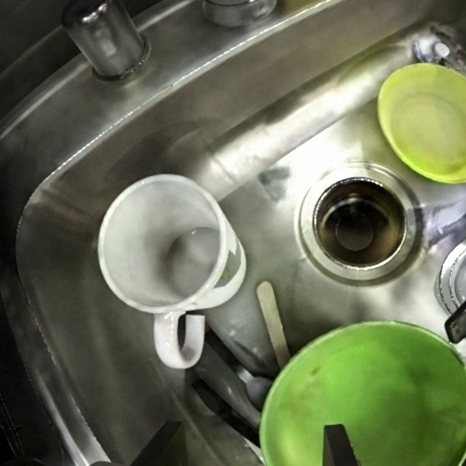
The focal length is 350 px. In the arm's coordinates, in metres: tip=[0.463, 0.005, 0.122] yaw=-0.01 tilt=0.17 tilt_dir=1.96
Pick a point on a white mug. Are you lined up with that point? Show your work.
White mug: at (168, 243)
Where the gripper would land: (280, 381)
Gap right in the picture ≈ -0.103 m
Gap up in the picture ≈ 0.106 m
Picture right, in the arm's axes = (cos(yaw), sin(yaw)) = (cos(-0.01), sin(-0.01)) = (1.000, -0.010)
Picture up, in the arm's axes = (-sin(yaw), cos(yaw)) = (0.010, 1.000)
Move = gap right × picture right + gap up × picture up = -0.103 × (1.000, -0.010) + 0.106 × (0.010, 1.000) = (-0.102, 0.107) m
Target = tip + move = (0.463, 0.005) + (-0.102, 0.107) = (0.361, 0.112) m
Distance to move = √((-0.102)² + 0.107²) = 0.148 m
Lined up (within 0.02 m)? 0.148 ≥ 0.02, so no
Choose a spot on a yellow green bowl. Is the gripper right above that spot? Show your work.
Yellow green bowl: at (453, 110)
Where the gripper would land: (280, 381)
Gap right in the picture ≈ 0.178 m
Gap up in the picture ≈ 0.243 m
Picture right, in the arm's axes = (cos(yaw), sin(yaw)) = (cos(-0.01), sin(-0.01)) = (1.000, -0.010)
Picture up, in the arm's axes = (-sin(yaw), cos(yaw)) = (0.010, 1.000)
Move = gap right × picture right + gap up × picture up = 0.178 × (1.000, -0.010) + 0.243 × (0.010, 1.000) = (0.180, 0.241) m
Target = tip + move = (0.463, 0.005) + (0.180, 0.241) = (0.643, 0.246) m
Distance to move = √(0.180² + 0.241²) = 0.301 m
Lined up (within 0.02 m)? 0.301 ≥ 0.02, so no
